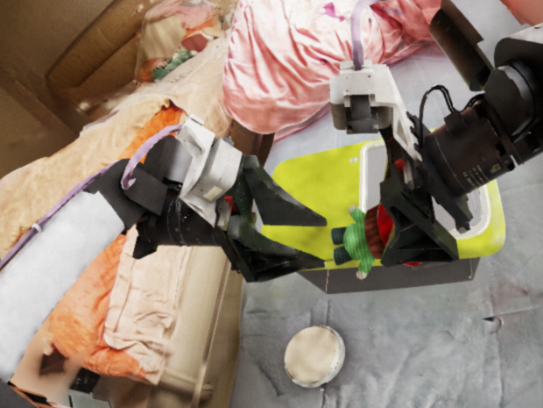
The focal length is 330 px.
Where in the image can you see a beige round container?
(316, 356)

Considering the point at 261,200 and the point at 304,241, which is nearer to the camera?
the point at 261,200

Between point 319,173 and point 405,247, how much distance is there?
27.4cm

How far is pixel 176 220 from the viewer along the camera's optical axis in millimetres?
344

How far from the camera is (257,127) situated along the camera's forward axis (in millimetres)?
921

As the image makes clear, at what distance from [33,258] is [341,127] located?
25.7 cm

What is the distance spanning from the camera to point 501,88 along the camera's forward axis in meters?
0.138

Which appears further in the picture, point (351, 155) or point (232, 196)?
point (351, 155)

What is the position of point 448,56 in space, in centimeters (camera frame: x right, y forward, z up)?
(13.9, 22.2, 11.9)

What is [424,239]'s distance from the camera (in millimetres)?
261

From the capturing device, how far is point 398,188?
20.9 cm

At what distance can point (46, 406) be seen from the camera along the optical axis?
0.616ft

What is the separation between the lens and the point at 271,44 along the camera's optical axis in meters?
0.783

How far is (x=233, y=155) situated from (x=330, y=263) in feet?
0.776

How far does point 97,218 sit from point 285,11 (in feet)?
2.479

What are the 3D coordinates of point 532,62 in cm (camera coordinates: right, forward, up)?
(12.4, 11.6, 7.1)

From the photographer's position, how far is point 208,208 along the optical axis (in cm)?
29.2

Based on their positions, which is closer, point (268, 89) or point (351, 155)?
point (351, 155)
